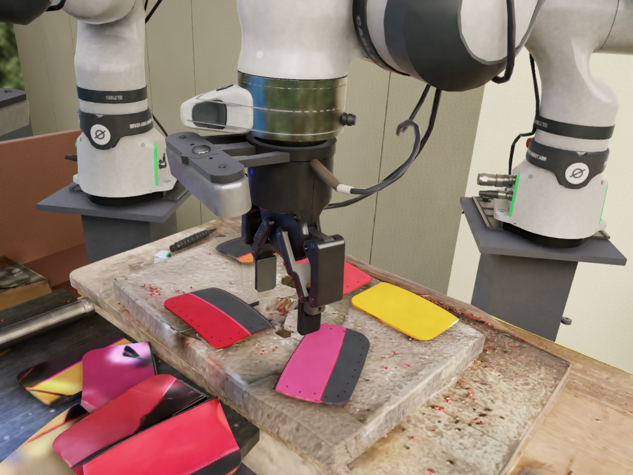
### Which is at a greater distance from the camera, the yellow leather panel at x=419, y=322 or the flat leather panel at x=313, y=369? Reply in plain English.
The yellow leather panel, I'd say.

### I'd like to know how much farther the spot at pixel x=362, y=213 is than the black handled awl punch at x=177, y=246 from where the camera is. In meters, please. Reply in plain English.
Close to 1.029 m.

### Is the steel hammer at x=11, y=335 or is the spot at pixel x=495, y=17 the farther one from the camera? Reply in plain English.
The farther one is the steel hammer at x=11, y=335.

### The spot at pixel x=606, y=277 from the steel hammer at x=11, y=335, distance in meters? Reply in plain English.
Somewhere around 1.367 m.

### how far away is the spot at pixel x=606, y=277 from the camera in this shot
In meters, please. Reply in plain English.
Estimated at 1.380 m.

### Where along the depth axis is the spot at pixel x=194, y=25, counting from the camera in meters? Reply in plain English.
Roughly 2.028 m.

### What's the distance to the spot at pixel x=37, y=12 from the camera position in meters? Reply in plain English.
Close to 0.533 m.

